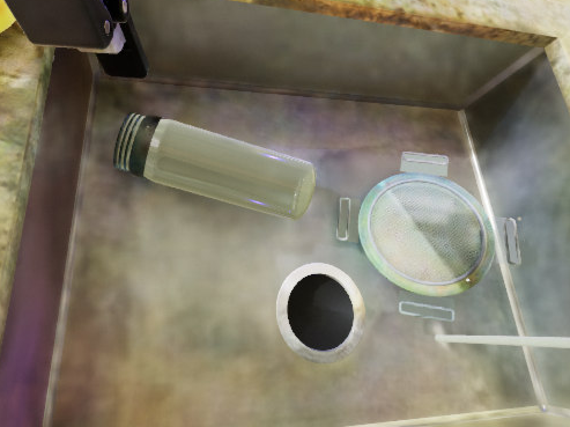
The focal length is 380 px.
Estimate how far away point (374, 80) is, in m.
0.500
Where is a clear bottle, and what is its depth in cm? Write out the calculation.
Position in the image: (236, 166)
Edges: (117, 138), (313, 192)
Size in pixels = sqrt((313 - 117)^2 + (192 - 138)^2) = 203 px
Physical size: about 20.3 cm
Depth = focal length * physical size / size in pixels = 380 * 20.3 / 203 = 38.0 cm
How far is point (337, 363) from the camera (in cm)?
40.0
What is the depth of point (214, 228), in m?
0.421
